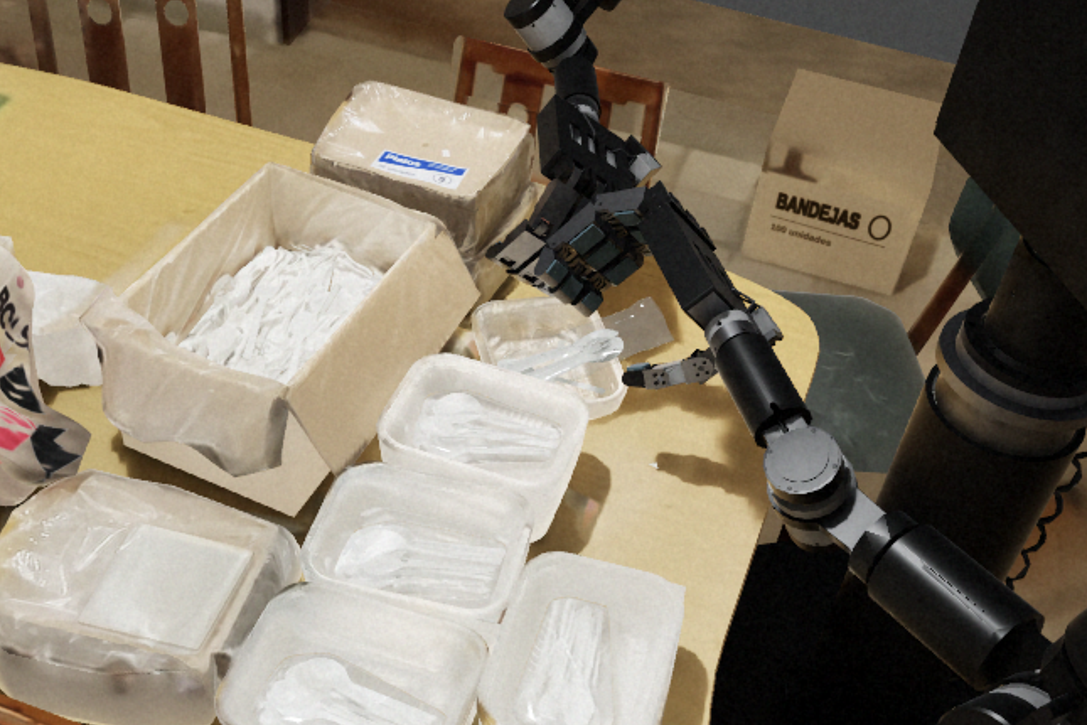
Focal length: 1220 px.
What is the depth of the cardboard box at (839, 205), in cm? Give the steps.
True span ≈ 49.2 cm
Edges: (822, 276), (869, 86)
Span in the image = √((869 - 822)² + (276 - 86)²) = 196 px
Depth = focal length × true span / span in the image = 1220 × 49.2 / 196 = 306.2 cm
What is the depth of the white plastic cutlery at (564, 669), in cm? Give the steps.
True span ≈ 7.2 cm
Edges: (527, 659), (611, 682)
Span in the image = √((611 - 527)² + (682 - 659)²) = 87 px
Depth = focal length × true span / span in the image = 1220 × 7.2 / 87 = 101.0 cm
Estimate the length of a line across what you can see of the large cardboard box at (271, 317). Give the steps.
True span ≈ 35.1 cm
Edges: (163, 461), (366, 192)
Span in the image = √((366 - 163)² + (461 - 192)²) = 337 px
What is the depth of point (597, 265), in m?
1.19
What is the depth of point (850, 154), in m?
2.73
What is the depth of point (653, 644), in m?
1.05
